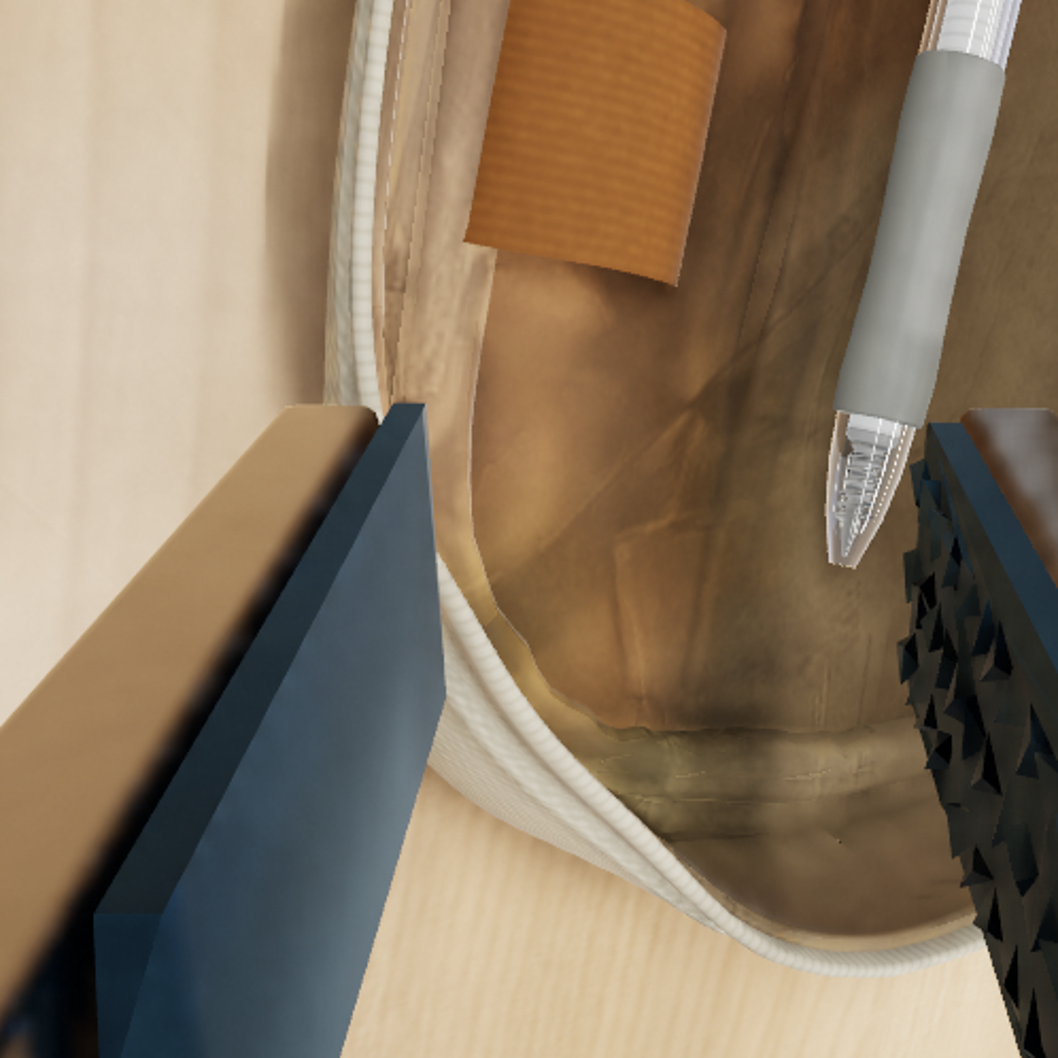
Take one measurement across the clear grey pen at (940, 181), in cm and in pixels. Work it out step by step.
Physical size ≈ 1.0 cm
Edges: (890, 170), (976, 190)
Size in the image = √((976 − 890)² + (190 − 170)²) = 88 px
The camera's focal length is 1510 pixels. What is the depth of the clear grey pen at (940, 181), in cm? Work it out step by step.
Depth = focal length × physical size / size in the image = 1510 × 1.0 / 88 = 17.2 cm
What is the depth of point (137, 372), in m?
0.132
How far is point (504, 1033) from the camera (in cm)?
17.3
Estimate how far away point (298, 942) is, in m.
0.060
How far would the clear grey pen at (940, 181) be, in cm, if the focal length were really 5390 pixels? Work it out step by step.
Depth = focal length × physical size / size in the image = 5390 × 1.0 / 88 = 61.2 cm
